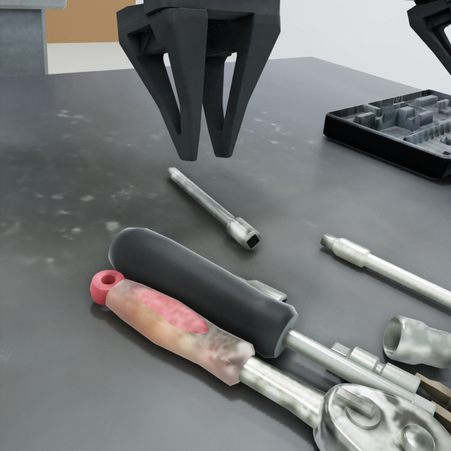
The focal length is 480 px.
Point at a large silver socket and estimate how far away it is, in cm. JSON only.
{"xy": [429, 344], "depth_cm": 18.6}
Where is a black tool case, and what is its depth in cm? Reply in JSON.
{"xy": [398, 140], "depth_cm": 38.4}
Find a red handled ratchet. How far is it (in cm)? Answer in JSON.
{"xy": [371, 424], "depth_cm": 14.7}
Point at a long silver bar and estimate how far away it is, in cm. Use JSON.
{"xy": [352, 251], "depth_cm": 25.1}
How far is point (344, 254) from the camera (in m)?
0.253
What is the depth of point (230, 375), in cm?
16.6
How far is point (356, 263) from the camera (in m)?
0.251
